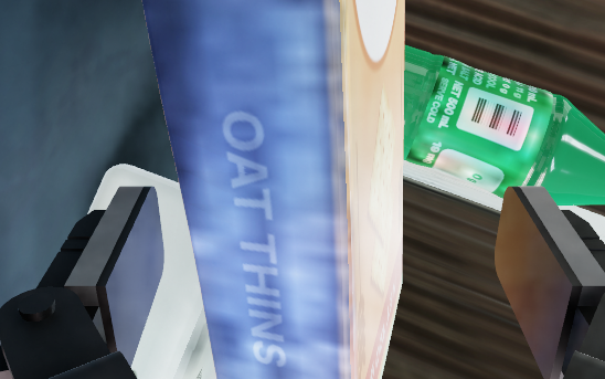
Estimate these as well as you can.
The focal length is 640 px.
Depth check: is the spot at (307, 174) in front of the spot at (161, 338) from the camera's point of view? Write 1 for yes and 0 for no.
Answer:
1
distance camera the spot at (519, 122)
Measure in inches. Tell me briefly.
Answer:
The spot at (519, 122) sits 12.9 inches from the camera.
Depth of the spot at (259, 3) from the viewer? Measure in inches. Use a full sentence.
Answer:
The camera is separated from the spot at (259, 3) by 4.7 inches.
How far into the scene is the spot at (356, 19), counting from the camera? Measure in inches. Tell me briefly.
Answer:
The camera depth at the spot at (356, 19) is 5.1 inches.
